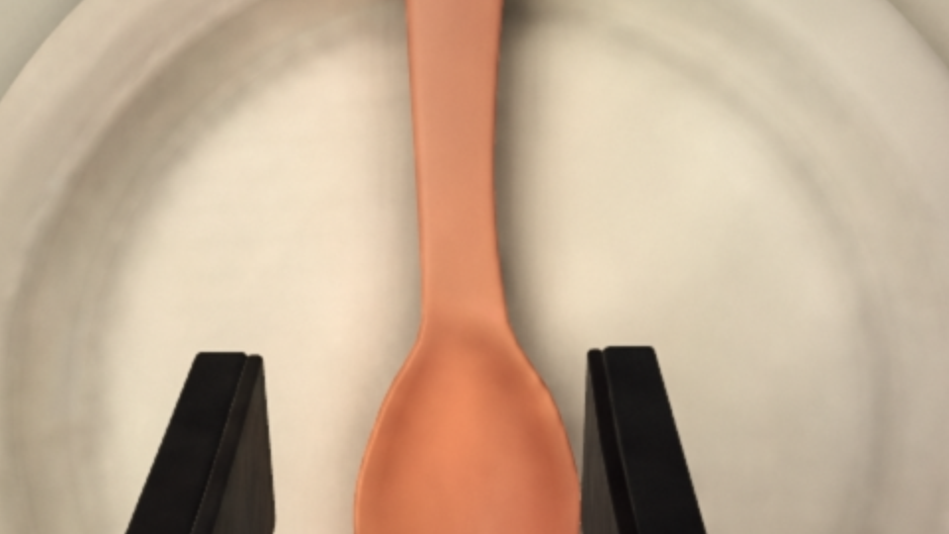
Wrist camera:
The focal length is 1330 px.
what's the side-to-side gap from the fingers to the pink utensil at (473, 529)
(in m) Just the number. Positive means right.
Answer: 0.007
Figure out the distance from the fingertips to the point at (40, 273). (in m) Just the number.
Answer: 0.090
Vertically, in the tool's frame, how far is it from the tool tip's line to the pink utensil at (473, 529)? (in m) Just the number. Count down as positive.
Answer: 0.047
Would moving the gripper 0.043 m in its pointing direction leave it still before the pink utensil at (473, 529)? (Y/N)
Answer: Y
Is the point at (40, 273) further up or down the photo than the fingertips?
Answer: up
